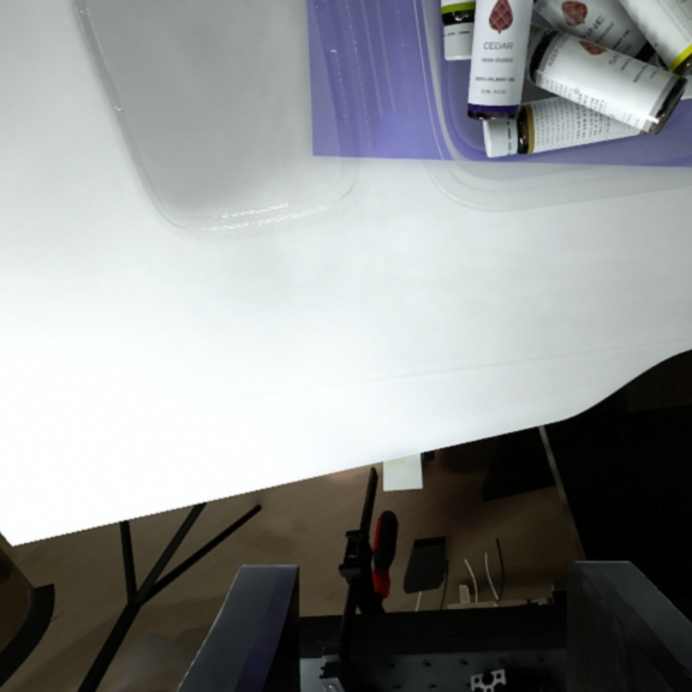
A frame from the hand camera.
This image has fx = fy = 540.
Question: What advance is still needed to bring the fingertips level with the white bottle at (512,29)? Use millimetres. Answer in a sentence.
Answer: The forward offset of the white bottle at (512,29) from the gripper's fingertips along the gripper's pointing direction is 165 millimetres.

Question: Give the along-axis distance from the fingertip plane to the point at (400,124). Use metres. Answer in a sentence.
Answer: Depth-wise, along the approach, the point at (400,124) lies in front of the fingers by 0.23 metres.

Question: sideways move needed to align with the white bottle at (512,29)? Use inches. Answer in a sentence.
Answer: Measured left/right from the fingertips, the white bottle at (512,29) sits 2 inches to the right.

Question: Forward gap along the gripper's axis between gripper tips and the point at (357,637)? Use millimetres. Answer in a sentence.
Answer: The gripper's remaining advance to be level with the point at (357,637) is 371 millimetres.

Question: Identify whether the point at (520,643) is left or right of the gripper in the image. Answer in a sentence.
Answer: In the photo, the point at (520,643) is found to the right of the gripper.

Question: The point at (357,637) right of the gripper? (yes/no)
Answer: no

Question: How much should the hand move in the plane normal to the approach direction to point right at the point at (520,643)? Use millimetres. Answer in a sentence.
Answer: The in-plane displacement from the gripper axis to the point at (520,643) amounts to 108 millimetres to the right and 222 millimetres down.

